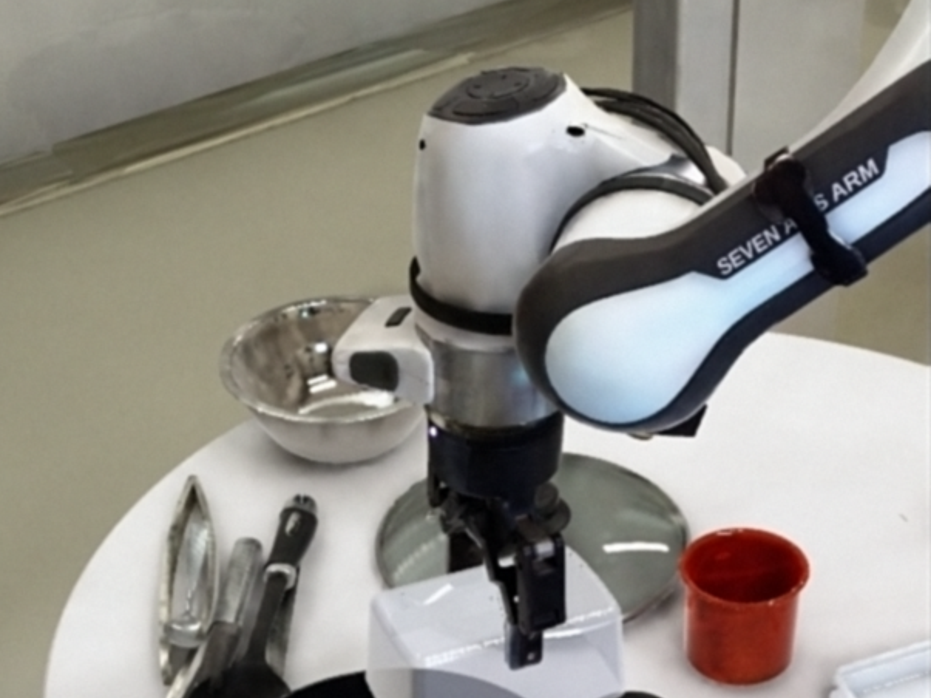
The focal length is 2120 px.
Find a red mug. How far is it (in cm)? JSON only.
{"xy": [746, 573], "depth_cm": 156.8}
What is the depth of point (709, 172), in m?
1.05
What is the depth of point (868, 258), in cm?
94.6
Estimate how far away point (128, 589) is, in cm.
167.7
